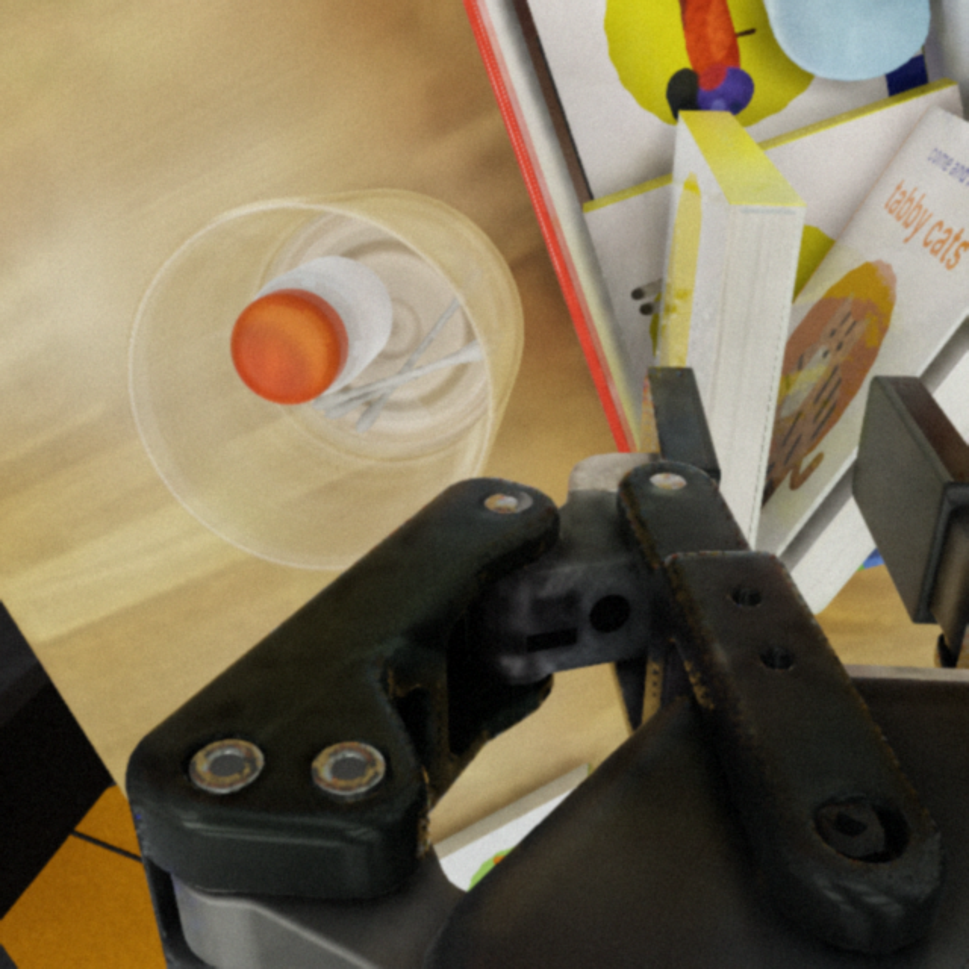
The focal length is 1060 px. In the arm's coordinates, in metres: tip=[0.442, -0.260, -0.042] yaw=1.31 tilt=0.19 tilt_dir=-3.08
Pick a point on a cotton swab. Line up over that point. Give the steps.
Cotton swab: at (330, 398)
Where the gripper would land: (755, 390)
Gap right in the picture ≈ -0.114 m
Gap up in the picture ≈ -0.037 m
Picture right, in the arm's axes = (cos(yaw), sin(yaw)) = (cos(1.31), sin(1.31)) = (0.258, 0.966)
Picture up, in the arm's axes = (-sin(yaw), cos(yaw)) = (-0.966, 0.258)
Move = gap right × picture right + gap up × picture up = -0.114 × (0.258, 0.966) + (-0.037) × (-0.966, 0.258) = (0.006, -0.120) m
New position = tip + move = (0.442, -0.260) + (0.006, -0.120) = (0.448, -0.380) m
Distance to move = √(0.006² + (-0.120)²) = 0.120 m
Lined up before moving (within 0.02 m)? 0.120 ≥ 0.02, so no
